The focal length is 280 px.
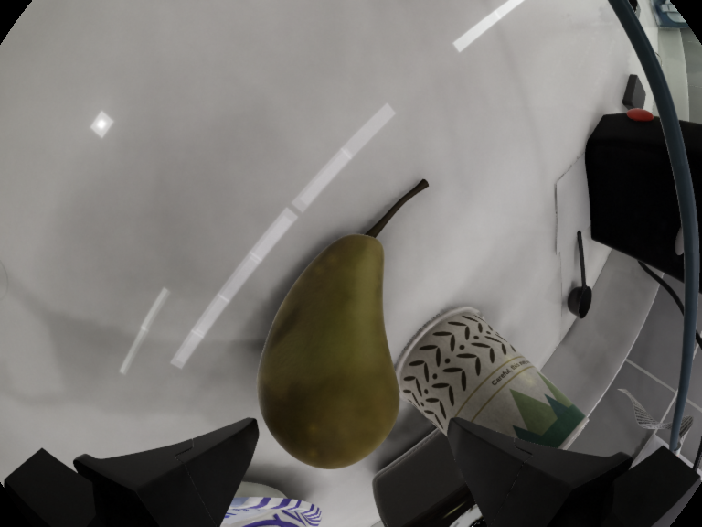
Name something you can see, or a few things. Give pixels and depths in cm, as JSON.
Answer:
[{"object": "black spoon", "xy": [583, 303], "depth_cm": 27.1}, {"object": "pear", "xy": [328, 312], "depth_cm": 10.9}, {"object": "dark gray square slab", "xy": [628, 101], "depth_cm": 21.7}, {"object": "napkin", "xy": [569, 193], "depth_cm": 20.7}]

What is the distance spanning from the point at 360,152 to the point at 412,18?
0.268 feet

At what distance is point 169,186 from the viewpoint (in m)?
0.095

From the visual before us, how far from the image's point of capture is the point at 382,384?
4.21 inches

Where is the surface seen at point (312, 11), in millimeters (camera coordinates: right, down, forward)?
(-17, -110, 90)

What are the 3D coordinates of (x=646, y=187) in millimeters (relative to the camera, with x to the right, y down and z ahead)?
(266, -69, 149)

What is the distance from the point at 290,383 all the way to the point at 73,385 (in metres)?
0.138

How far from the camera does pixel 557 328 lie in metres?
0.299

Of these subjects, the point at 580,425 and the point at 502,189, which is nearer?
the point at 580,425

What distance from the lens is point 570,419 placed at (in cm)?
9.9

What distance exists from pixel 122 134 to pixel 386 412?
0.155 meters

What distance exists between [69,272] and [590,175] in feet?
1.328

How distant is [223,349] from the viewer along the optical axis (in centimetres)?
12.9

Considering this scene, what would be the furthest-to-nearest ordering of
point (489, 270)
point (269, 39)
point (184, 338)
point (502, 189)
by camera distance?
point (489, 270)
point (502, 189)
point (184, 338)
point (269, 39)

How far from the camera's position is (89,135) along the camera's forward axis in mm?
72

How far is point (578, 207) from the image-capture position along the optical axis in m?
0.223

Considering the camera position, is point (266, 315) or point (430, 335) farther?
point (430, 335)

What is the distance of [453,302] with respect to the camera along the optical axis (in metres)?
0.183
